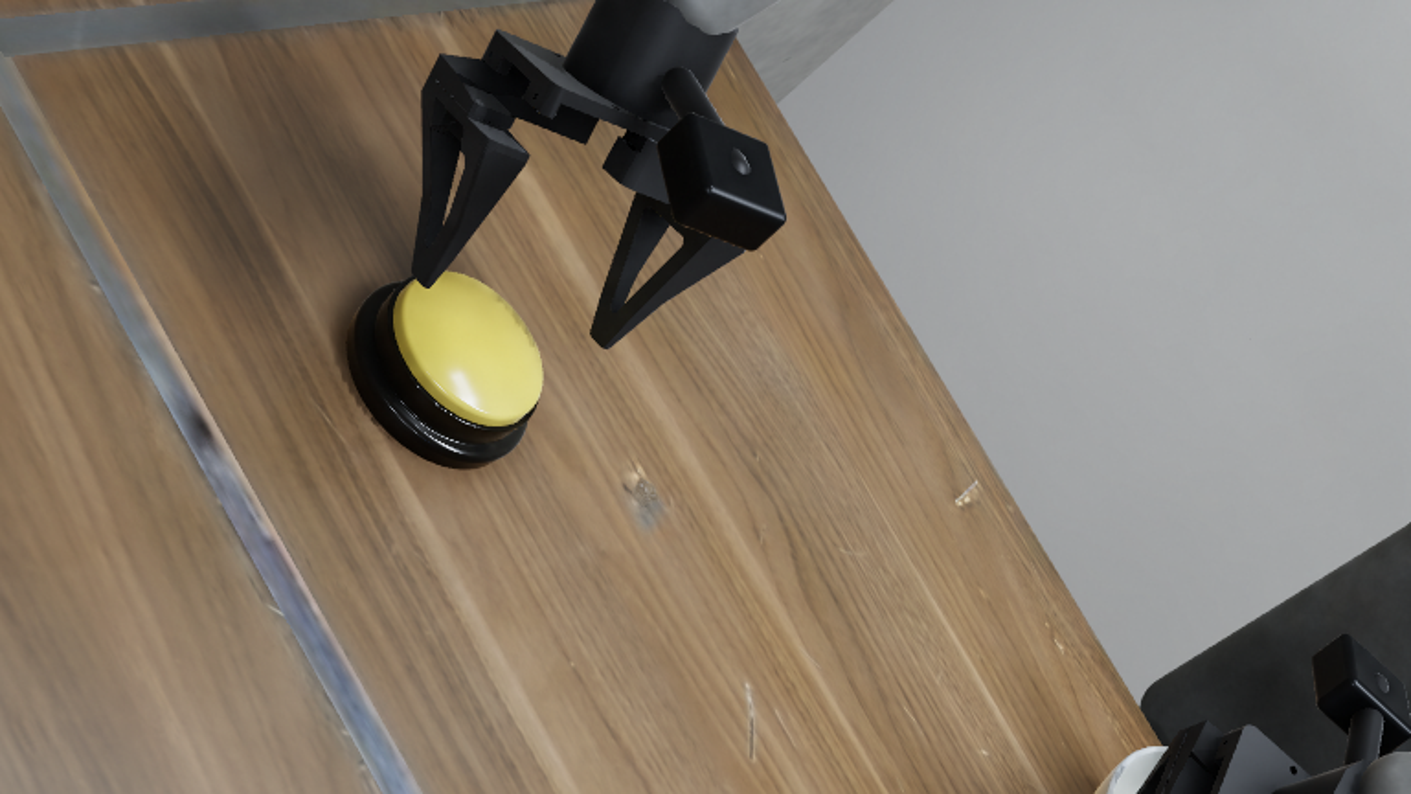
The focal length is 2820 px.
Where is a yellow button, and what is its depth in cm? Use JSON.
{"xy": [480, 396], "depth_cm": 115.5}
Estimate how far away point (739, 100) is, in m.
1.465
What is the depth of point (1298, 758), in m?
1.573
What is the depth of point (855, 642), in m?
1.288
